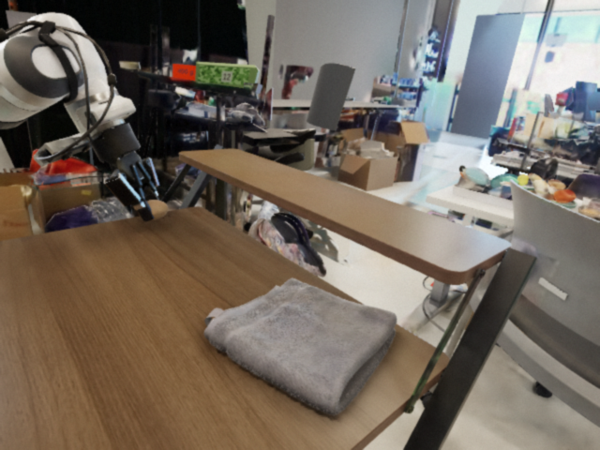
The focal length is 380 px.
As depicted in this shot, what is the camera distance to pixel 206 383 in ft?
1.253

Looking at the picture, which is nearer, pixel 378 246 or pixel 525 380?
pixel 378 246

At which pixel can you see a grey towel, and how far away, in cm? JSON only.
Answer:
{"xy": [322, 332], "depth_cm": 43.3}

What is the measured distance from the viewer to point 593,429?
1241 millimetres

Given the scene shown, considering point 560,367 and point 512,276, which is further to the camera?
point 560,367

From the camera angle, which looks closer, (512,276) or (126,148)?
(512,276)

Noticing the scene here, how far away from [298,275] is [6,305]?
39.1 centimetres

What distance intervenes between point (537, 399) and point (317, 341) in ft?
4.384

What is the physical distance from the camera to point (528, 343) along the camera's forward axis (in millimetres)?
873

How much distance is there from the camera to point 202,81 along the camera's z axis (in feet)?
6.378

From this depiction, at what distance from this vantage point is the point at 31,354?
40.1cm

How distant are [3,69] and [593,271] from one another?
40.94 inches

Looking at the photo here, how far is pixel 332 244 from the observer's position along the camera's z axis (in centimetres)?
243.5

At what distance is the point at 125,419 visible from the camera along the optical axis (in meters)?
0.337

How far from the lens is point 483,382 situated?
139.8cm

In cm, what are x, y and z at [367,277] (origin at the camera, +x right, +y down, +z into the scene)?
(37.2, 29.0, 206.2)

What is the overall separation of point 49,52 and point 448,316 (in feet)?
5.809

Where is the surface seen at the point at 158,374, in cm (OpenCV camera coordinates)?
(-14.6, 15.4, 38.9)
